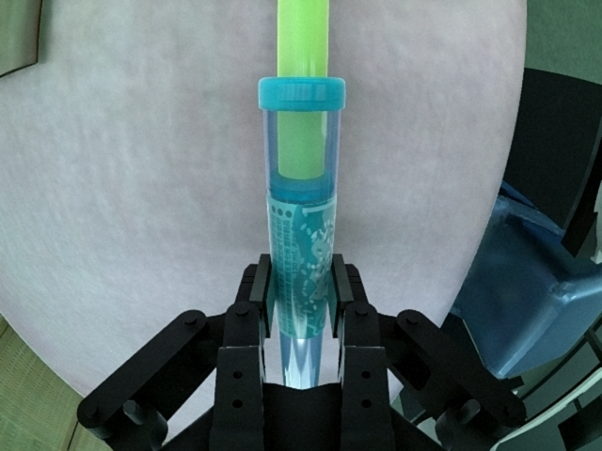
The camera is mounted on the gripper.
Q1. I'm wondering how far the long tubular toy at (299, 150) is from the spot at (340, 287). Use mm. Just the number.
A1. 56

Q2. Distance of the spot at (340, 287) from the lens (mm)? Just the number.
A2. 107

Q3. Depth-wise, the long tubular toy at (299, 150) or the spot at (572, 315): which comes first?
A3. long tubular toy at (299, 150)

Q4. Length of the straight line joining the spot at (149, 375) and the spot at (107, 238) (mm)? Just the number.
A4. 151

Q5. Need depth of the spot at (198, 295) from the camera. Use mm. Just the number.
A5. 201

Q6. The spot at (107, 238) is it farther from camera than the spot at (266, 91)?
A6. Yes.

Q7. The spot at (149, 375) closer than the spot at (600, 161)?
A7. Yes.

